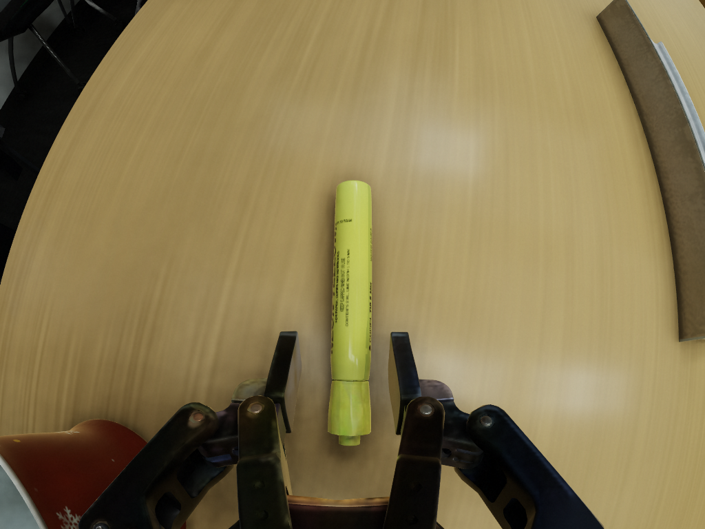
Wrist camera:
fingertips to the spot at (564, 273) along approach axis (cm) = 3.4
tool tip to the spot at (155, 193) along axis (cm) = 7.2
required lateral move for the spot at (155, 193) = left
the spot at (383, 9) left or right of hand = right
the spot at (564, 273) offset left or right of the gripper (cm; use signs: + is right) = 11.7
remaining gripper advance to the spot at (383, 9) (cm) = 17.8
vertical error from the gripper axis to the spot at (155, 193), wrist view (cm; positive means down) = -4.9
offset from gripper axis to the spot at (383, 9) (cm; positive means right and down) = (2.7, -16.7)
